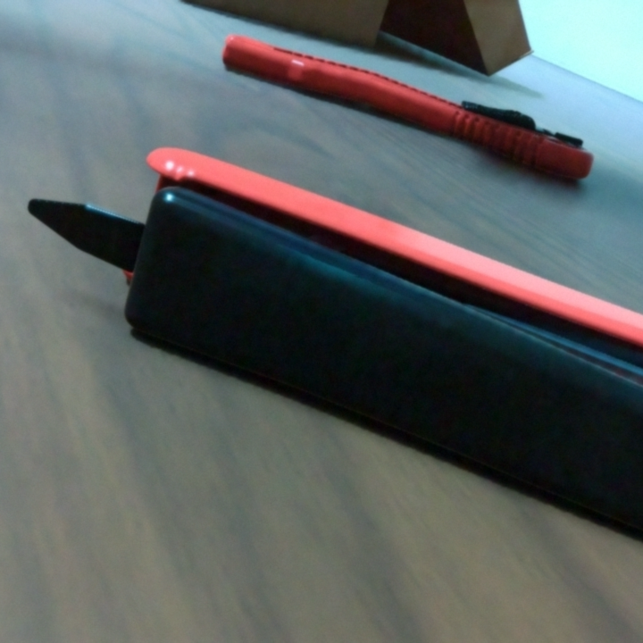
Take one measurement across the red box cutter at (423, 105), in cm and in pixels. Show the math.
True size ≈ 14.7 cm
Endpoints: (225, 40), (593, 161)
Apparent size = sqrt((593 - 225)^2 + (161 - 40)^2) = 387 px
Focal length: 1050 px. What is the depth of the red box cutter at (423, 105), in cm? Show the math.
Depth = focal length * true size / apparent size = 1050 * 14.7 / 387 = 39.9 cm
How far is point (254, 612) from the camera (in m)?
0.099
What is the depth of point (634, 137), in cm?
65.5
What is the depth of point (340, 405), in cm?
14.8
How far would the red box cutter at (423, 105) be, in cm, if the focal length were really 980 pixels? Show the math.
Depth = focal length * true size / apparent size = 980 * 14.7 / 387 = 37.2 cm
